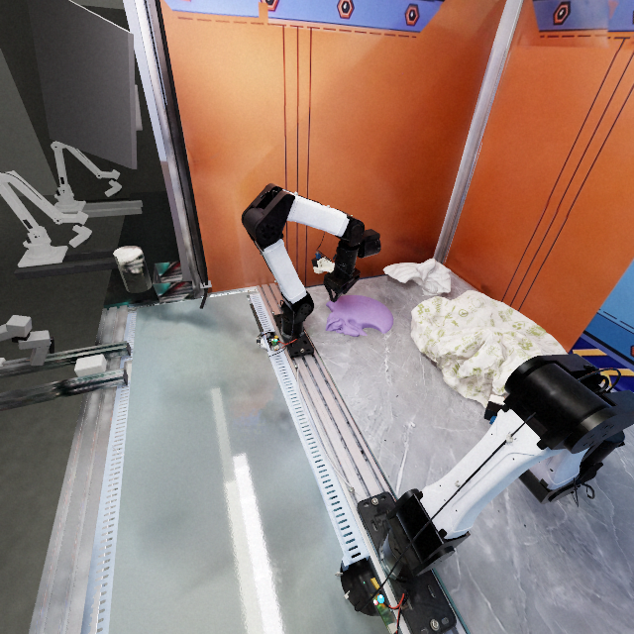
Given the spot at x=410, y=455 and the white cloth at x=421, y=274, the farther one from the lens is the white cloth at x=421, y=274.
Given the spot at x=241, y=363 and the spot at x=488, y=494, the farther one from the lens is the spot at x=241, y=363.
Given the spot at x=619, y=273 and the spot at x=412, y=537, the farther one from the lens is the spot at x=619, y=273.
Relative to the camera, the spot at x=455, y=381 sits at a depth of 82.8 cm.
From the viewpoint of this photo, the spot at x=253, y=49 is 81.9 cm away.
